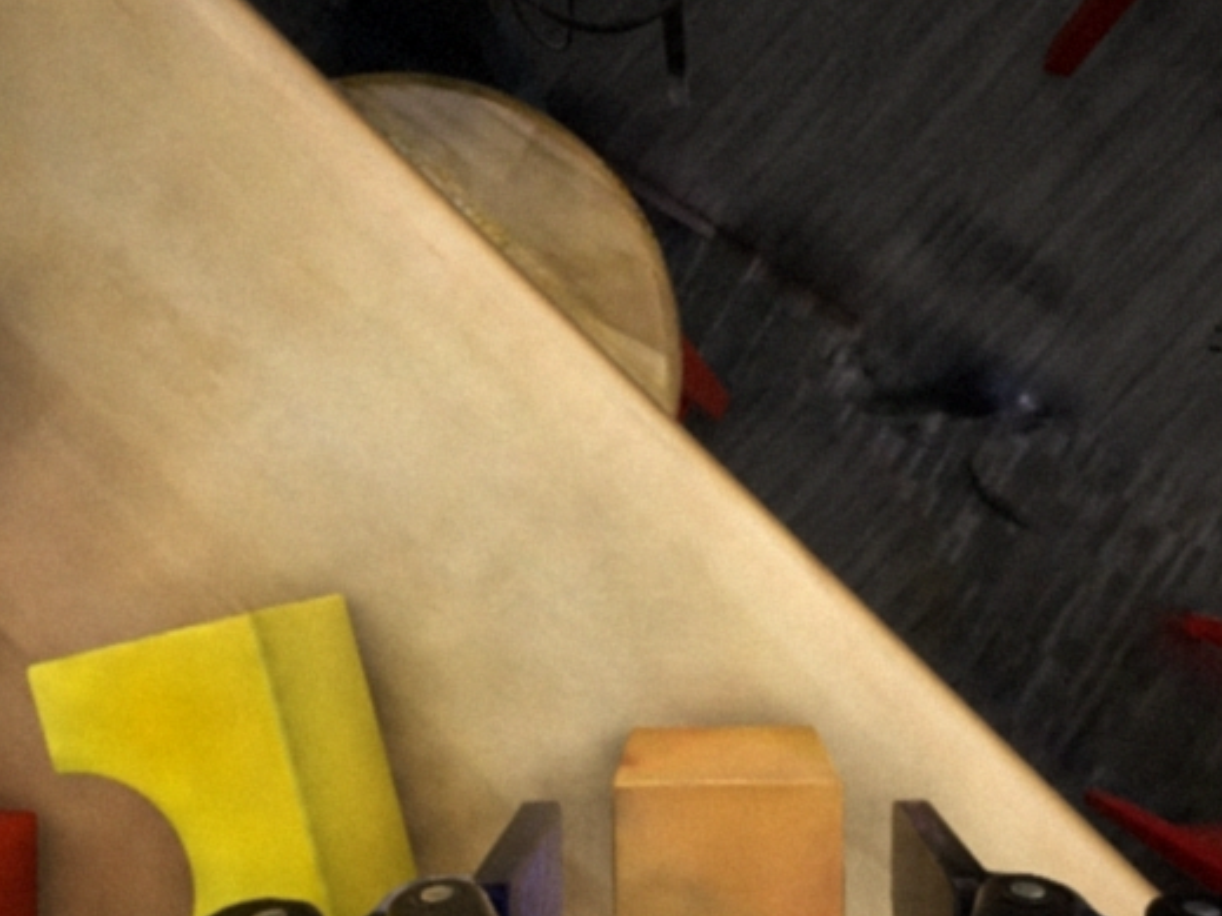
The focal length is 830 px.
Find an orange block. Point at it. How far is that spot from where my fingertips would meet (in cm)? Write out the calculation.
Where the fingertips would meet: pixel (726, 842), depth: about 15.4 cm
Orange block: pixel (766, 874), depth: about 13.4 cm
Ahead = object depth - fingertip depth = 13.4 - 15.4 = -2.0 cm
Right of the fingertips: about 0.6 cm
Down from the fingertips: about -0.2 cm
Straight-line distance = sqrt(ahead^2 + right^2 + down^2) = sqrt((-2.0)^2 + 0.6^2 + (-0.2)^2) = 2.1 cm
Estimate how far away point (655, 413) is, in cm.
17.5
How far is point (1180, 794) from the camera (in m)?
1.15
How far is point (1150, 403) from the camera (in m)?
1.13
